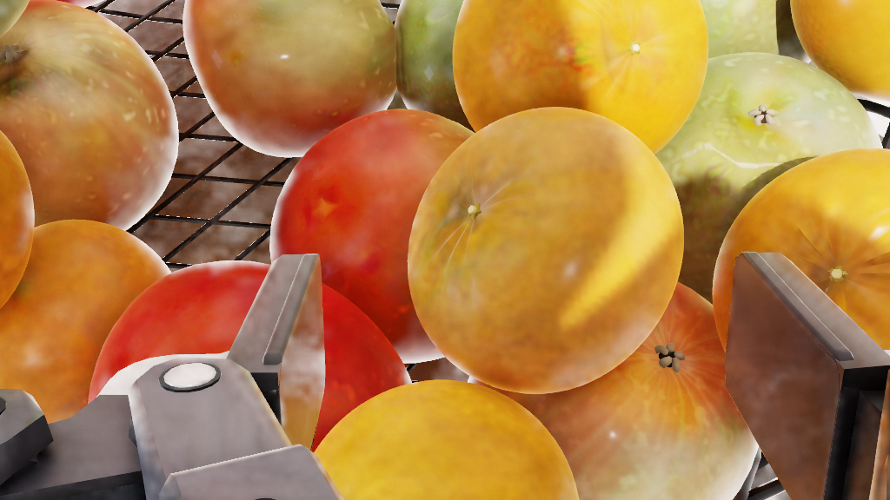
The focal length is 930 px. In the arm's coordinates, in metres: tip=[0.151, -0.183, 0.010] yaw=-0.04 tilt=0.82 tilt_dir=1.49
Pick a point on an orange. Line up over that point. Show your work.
Orange: pixel (581, 228)
Spot straight below the gripper: (511, 349)
Gap right in the picture ≈ 0.010 m
Gap up in the picture ≈ 0.015 m
Picture right, in the arm's axes = (cos(yaw), sin(yaw)) = (cos(-0.04), sin(-0.04)) = (0.999, -0.040)
Picture up, in the arm's axes = (-sin(yaw), cos(yaw)) = (0.040, 0.999)
Move = gap right * picture right + gap up * picture up = 0.010 * (0.999, -0.040) + 0.015 * (0.040, 0.999) = (0.011, 0.015) m
Target = tip + move = (0.151, -0.183) + (0.011, 0.015) = (0.162, -0.168) m
Distance to move = sqrt(0.011^2 + 0.015^2) = 0.019 m
Lined up before the move (within 0.02 m)? 0.019 < 0.02, so yes
